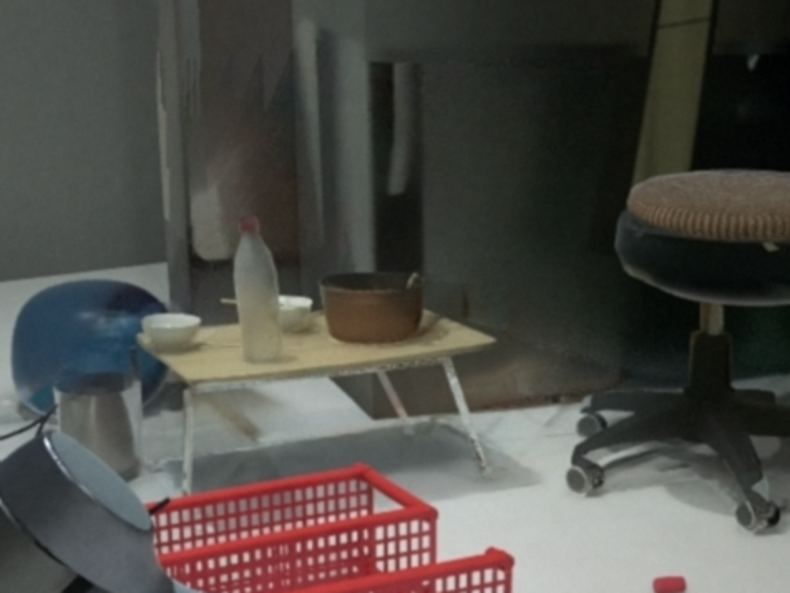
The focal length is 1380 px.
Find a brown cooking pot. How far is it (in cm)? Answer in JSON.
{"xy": [360, 313], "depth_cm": 243.3}
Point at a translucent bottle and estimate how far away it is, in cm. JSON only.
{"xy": [256, 254], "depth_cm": 229.7}
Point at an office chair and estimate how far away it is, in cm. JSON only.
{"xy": [722, 241], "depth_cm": 214.4}
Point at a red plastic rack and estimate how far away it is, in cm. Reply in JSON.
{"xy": [382, 585], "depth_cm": 170.3}
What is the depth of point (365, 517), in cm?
190.9
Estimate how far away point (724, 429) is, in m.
2.363
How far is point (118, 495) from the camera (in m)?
0.914
